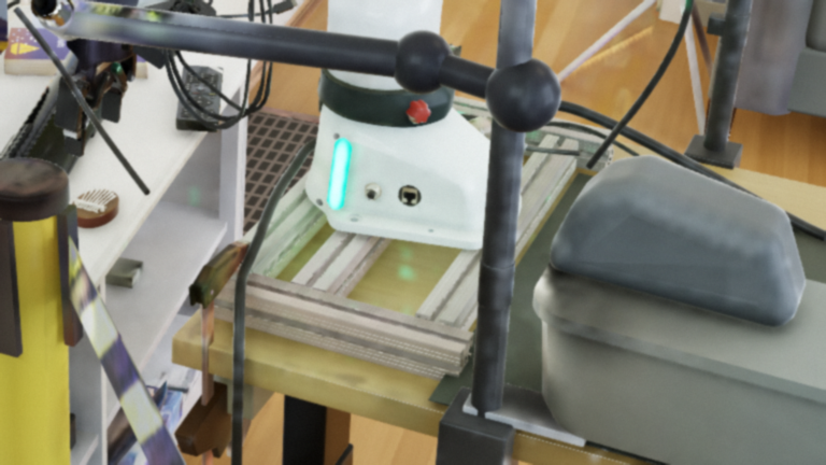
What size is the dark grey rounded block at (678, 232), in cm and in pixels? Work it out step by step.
Real span: about 19.4 cm
Endpoints: (573, 204), (802, 266)
Apparent span = sqrt((802 - 573)^2 + (266 - 204)^2) = 237 px
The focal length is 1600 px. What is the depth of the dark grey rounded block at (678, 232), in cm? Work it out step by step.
Distance = focal length * real span / apparent span = 1600 * 19.4 / 237 = 131.0 cm
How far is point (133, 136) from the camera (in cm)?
205.0
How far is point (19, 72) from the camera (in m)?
2.167
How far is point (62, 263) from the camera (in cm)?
111.5
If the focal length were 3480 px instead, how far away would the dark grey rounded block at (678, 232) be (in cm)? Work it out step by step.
Distance = focal length * real span / apparent span = 3480 * 19.4 / 237 = 284.9 cm
